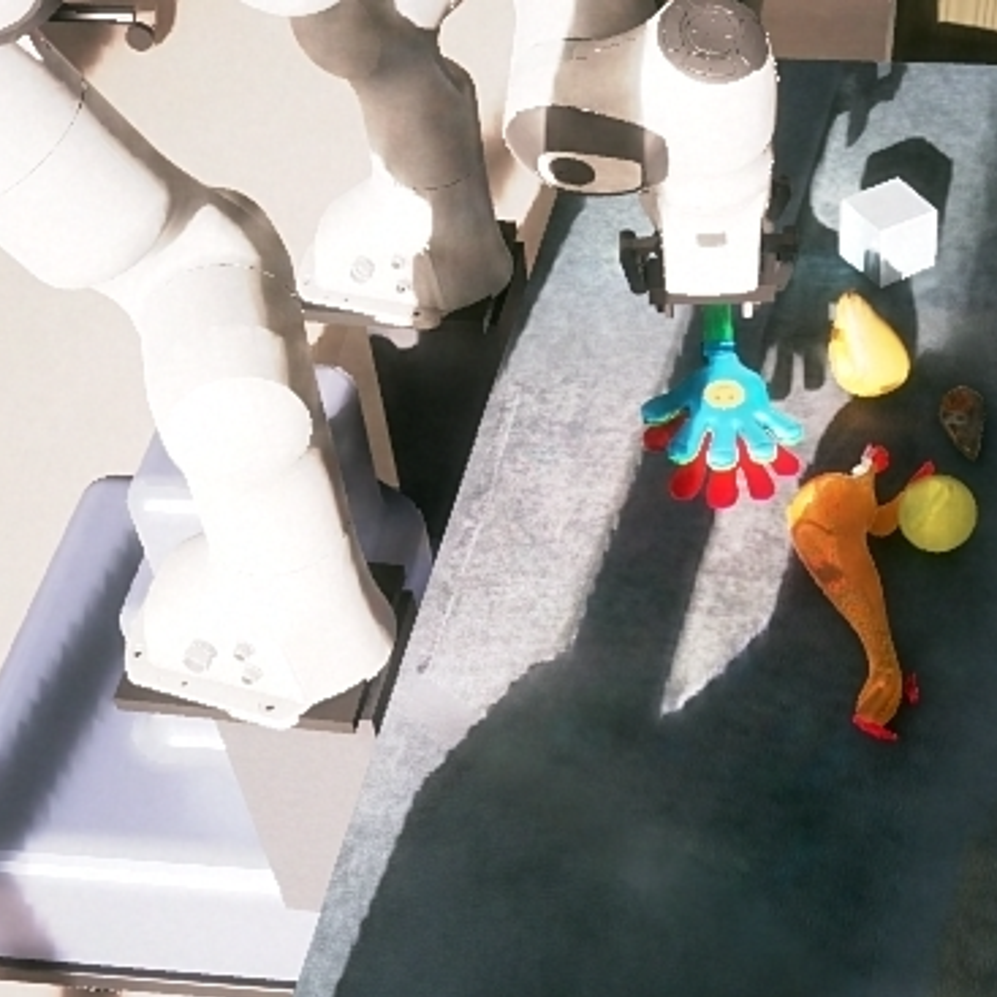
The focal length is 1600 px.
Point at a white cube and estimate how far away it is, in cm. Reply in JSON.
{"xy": [881, 229], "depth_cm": 158.8}
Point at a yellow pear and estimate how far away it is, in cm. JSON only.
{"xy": [857, 343], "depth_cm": 148.4}
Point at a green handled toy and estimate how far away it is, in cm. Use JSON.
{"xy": [723, 403], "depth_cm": 130.5}
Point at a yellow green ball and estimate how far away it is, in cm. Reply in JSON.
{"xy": [925, 522], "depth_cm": 134.3}
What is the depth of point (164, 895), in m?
1.618
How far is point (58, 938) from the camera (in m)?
1.711
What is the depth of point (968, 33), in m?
2.153
